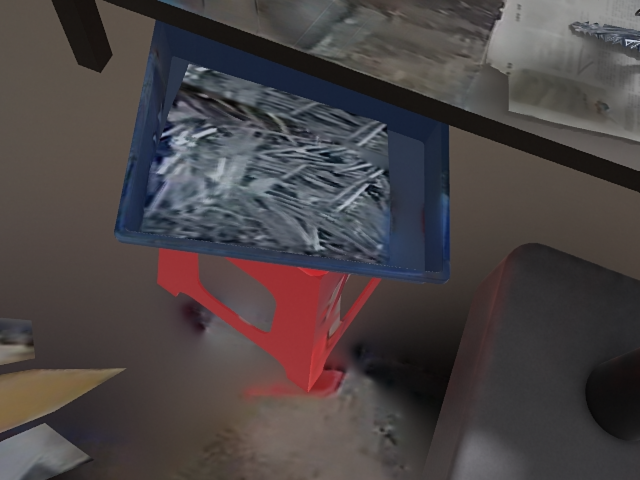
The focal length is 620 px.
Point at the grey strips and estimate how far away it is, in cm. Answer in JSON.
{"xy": [320, 163], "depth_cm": 87.9}
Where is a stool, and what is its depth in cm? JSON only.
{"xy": [308, 291], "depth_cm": 89.5}
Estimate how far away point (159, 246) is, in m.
0.77
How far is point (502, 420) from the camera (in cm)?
98.6
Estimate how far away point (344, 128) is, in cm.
90.6
